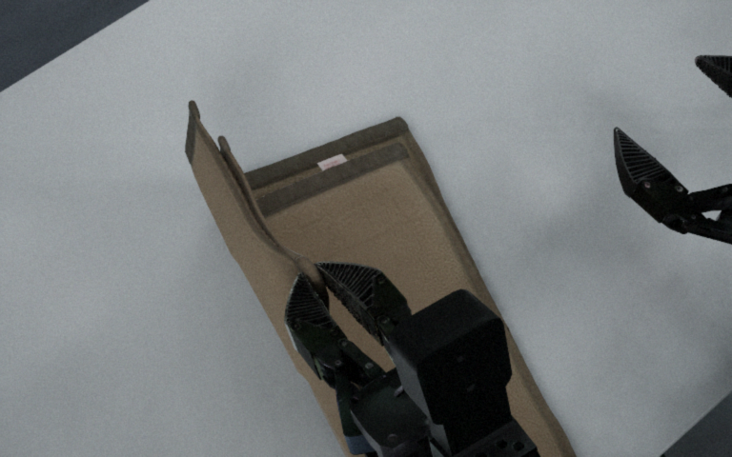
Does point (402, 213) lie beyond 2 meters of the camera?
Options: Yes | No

No

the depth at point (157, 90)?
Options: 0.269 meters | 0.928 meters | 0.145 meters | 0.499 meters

0.928 meters

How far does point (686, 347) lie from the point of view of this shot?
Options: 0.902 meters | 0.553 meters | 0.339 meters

0.902 meters

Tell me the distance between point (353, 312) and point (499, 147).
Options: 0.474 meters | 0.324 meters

0.324 meters

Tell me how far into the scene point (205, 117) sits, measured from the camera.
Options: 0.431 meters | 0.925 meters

0.925 meters

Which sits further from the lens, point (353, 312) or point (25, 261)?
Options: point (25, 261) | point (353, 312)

point (25, 261)

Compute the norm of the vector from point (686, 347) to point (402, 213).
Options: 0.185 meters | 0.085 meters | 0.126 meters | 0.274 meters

0.274 meters

